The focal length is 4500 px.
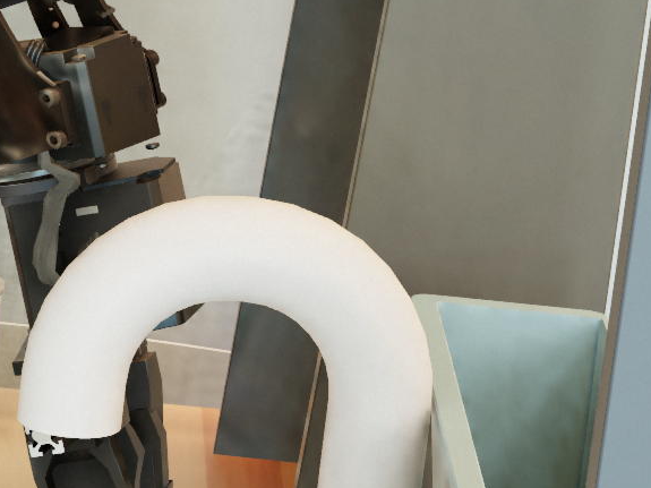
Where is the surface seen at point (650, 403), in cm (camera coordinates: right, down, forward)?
(4.6, 2.2, 63.3)

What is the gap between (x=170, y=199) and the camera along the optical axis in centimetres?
125.6

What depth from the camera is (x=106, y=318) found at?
44.25 inches

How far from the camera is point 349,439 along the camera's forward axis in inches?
44.90

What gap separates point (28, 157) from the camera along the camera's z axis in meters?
1.249

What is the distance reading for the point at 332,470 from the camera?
114.5 cm

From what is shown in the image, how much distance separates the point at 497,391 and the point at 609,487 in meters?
0.610

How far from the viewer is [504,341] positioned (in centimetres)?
124.3

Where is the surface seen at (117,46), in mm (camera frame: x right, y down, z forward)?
(-57, -54, 1239)

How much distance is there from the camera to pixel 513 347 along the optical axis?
124.3cm

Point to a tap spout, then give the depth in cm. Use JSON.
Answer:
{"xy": [87, 391], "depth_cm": 112.9}

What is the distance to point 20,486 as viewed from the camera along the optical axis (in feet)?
5.259
